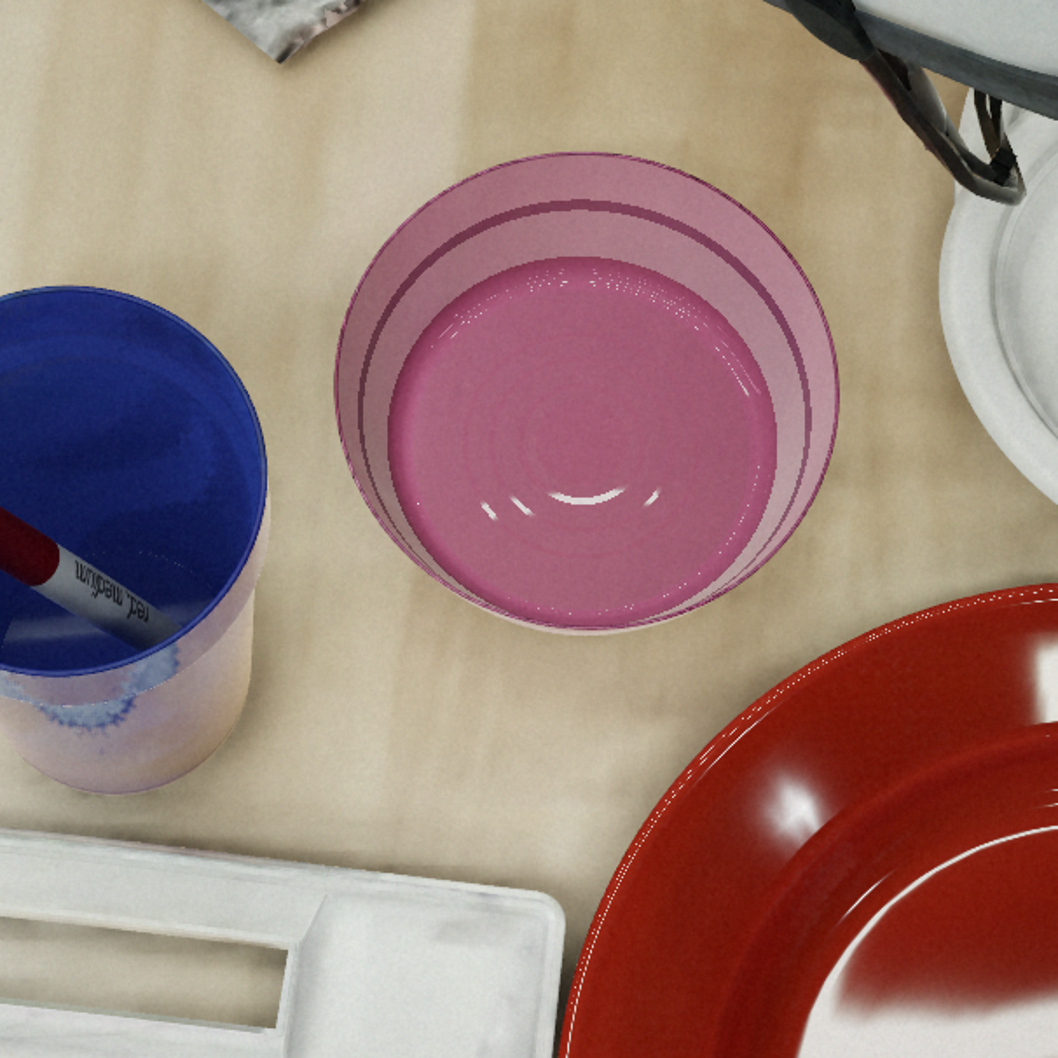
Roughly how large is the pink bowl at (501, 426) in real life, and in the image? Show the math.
Real size ≈ 11.9 cm
Opposite edges: (410, 214), (762, 567)
Apparent size = √((762 − 410)² + (567 − 214)²) = 499 px
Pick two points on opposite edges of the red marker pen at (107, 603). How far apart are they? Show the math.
Real size ≈ 1.2 cm
Opposite edges: (93, 626), (120, 584)
Apparent size = √((120 − 93)² + (626 − 584)²) = 50 px
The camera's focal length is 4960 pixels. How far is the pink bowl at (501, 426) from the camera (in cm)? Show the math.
Depth = focal length × real size ÷ apparent size = 4960 × 11.9 ÷ 499 = 118.3 cm
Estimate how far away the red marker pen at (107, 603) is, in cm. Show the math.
Depth = focal length × real size ÷ apparent size = 4960 × 1.2 ÷ 50 = 119.0 cm
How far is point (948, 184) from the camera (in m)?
1.233
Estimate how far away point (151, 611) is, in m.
1.153
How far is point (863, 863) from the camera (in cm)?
117.1
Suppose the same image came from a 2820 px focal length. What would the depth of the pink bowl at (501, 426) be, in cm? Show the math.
Depth = focal length × real size ÷ apparent size = 2820 × 11.9 ÷ 499 = 67.3 cm
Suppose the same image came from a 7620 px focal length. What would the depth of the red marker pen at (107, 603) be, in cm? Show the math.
Depth = focal length × real size ÷ apparent size = 7620 × 1.2 ÷ 50 = 182.9 cm
